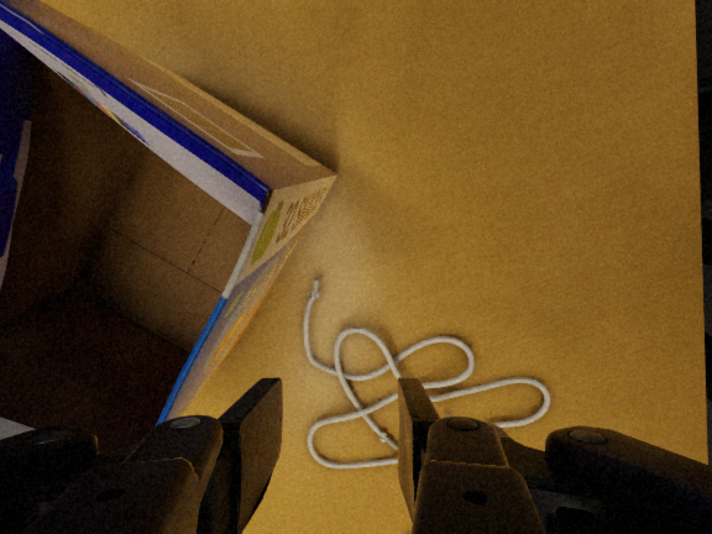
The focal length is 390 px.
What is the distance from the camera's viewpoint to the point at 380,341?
0.381 metres

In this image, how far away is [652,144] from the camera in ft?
1.174

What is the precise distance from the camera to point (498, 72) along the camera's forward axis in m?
0.344

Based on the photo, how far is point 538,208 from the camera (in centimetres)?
37.4

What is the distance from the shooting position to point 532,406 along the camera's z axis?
42.9 centimetres

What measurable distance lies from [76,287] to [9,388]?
13.6 centimetres

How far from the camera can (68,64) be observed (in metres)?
0.144

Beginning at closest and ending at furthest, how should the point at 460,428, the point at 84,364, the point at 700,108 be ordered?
the point at 460,428, the point at 84,364, the point at 700,108

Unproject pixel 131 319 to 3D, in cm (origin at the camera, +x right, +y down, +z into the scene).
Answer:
(-22.5, 5.3, 40.2)

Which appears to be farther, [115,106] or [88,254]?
[88,254]

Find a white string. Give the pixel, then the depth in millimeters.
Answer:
(357, 329), 383 millimeters

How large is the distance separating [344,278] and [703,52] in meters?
1.560

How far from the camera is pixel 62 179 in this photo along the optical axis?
28.3 cm

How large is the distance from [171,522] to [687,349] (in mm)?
531

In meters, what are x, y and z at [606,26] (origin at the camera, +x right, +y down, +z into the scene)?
(0.218, -0.209, 0.334)

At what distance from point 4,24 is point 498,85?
334 millimetres

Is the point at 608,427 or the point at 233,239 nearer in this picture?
the point at 233,239

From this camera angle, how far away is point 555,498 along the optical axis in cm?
5.7
